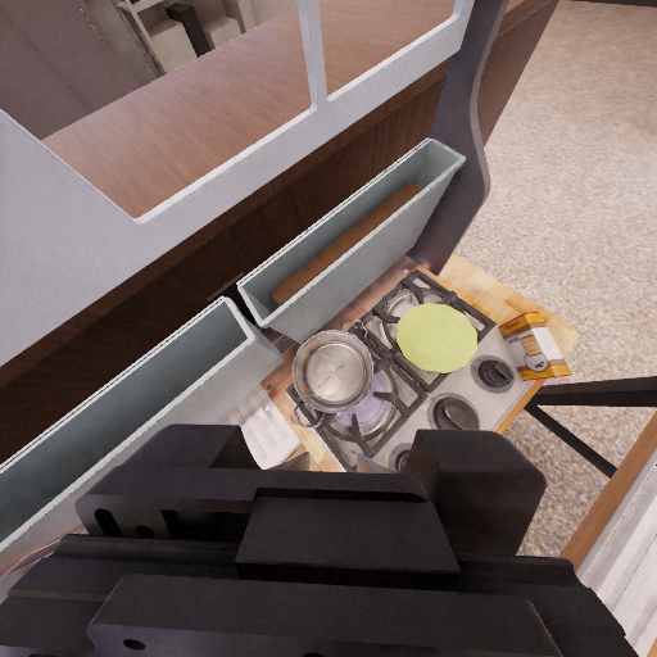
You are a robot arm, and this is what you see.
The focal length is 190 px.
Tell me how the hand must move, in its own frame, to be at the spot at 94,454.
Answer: Move 21.7 cm to the left, 3.1 cm down and 1.9 cm forward.
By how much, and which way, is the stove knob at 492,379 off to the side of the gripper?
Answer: Close to 19.4 cm to the right.
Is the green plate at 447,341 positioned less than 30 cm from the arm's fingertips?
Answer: yes
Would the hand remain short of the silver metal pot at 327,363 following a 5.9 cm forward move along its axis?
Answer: yes
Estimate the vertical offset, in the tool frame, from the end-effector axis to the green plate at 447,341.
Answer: Move 3.9 cm up.
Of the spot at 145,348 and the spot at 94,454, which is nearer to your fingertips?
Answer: The answer is the spot at 94,454.
